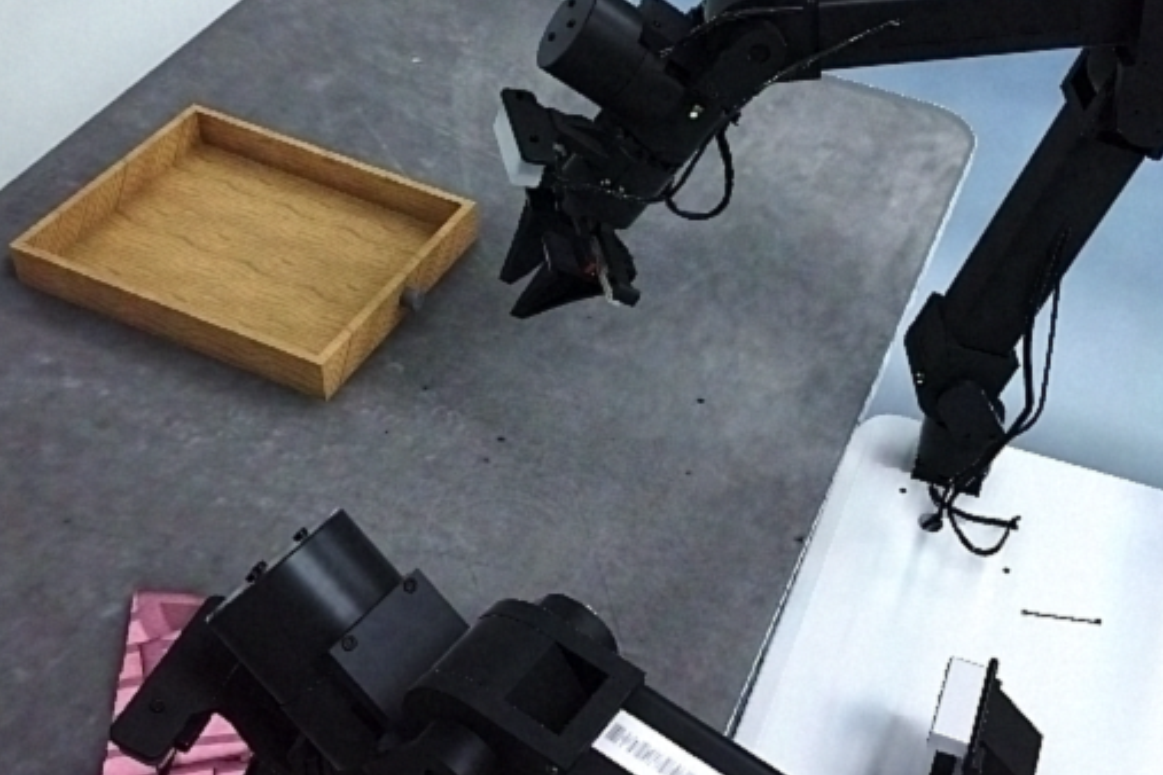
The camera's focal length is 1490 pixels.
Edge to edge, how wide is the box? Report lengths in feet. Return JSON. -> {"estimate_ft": 1.0}
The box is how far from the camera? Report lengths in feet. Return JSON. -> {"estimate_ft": 4.1}
